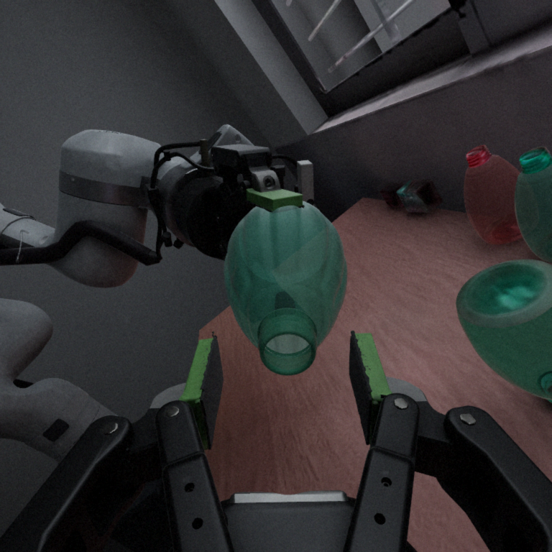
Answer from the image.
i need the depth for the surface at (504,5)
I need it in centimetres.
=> 43.8 centimetres, roughly.
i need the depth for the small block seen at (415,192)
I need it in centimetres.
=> 69.3 centimetres, roughly.
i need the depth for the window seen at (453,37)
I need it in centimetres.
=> 58.6 centimetres, roughly.
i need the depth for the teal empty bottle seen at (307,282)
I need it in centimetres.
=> 17.3 centimetres, roughly.
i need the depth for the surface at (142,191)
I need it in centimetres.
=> 39.4 centimetres, roughly.
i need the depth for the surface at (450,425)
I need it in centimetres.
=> 10.4 centimetres, roughly.
